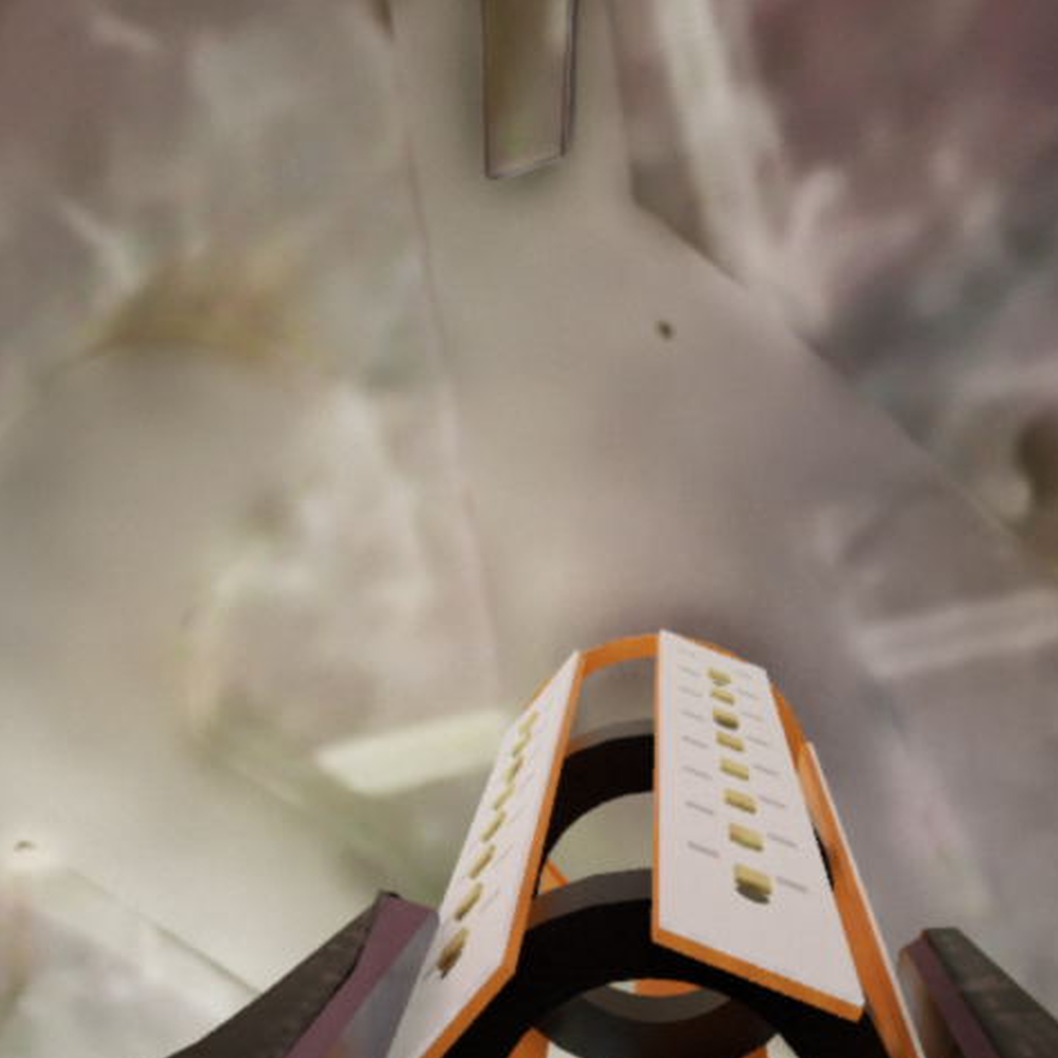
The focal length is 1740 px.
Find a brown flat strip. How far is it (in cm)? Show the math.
Location: (532, 30)
Edges: (479, 53), (568, 53)
Apparent size = 568 - 479 = 89 px
True size ~ 1.2 cm
Distance from the camera = focal length * true size / apparent size = 1740 * 1.2 / 89 = 23.5 cm
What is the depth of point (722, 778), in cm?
15.3
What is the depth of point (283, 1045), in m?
0.106
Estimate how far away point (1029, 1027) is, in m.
0.113
